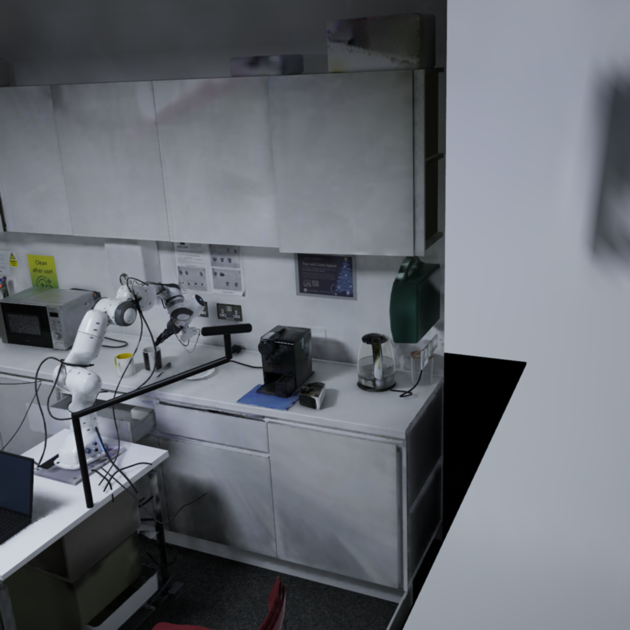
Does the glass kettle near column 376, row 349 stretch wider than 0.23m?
no
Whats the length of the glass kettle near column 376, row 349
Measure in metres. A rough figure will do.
It's 0.3m long.
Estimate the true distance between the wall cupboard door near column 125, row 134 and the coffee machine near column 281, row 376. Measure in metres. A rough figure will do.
My estimate is 1.3m.
